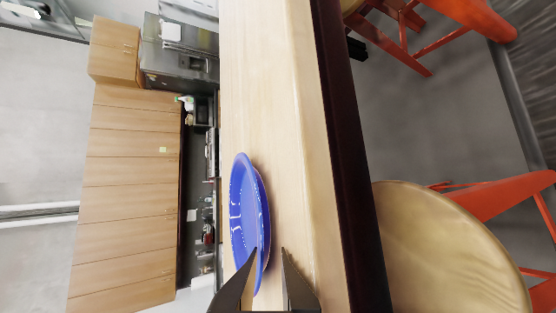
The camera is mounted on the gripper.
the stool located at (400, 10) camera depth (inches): 32
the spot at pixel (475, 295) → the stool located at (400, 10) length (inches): 43
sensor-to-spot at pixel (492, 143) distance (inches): 27
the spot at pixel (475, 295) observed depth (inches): 10
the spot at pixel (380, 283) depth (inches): 8
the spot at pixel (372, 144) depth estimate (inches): 46
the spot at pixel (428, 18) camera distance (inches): 35
